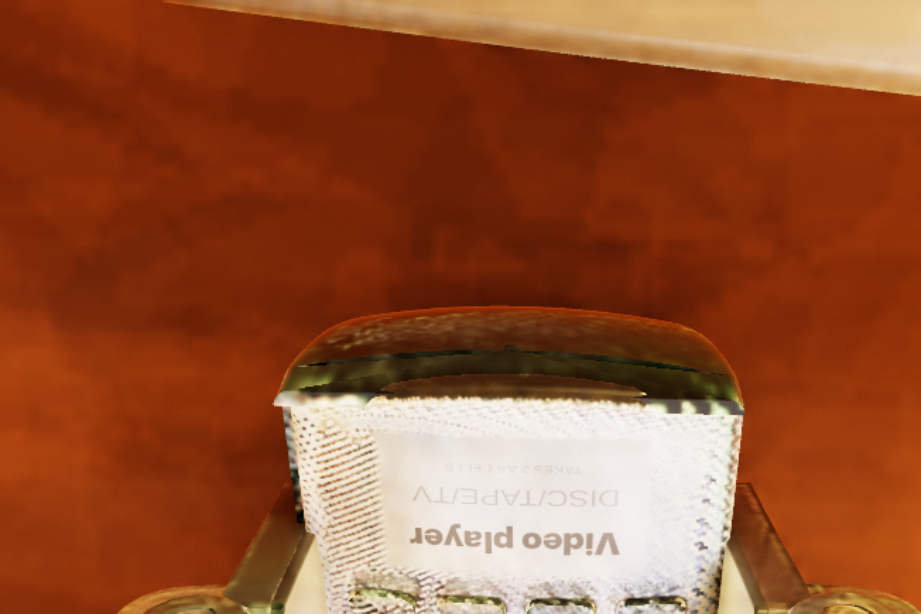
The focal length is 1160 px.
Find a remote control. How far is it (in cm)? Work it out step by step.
Position in the image: (509, 480)
Opposite edges: (320, 559), (723, 559)
Size in the image = 723 - 320 = 403 px
Physical size ≈ 4.7 cm
Distance from the camera = focal length × physical size / size in the image = 1160 × 4.7 / 403 = 13.5 cm
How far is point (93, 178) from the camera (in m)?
0.171
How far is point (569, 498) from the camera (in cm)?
12.8
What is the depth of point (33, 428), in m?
0.197
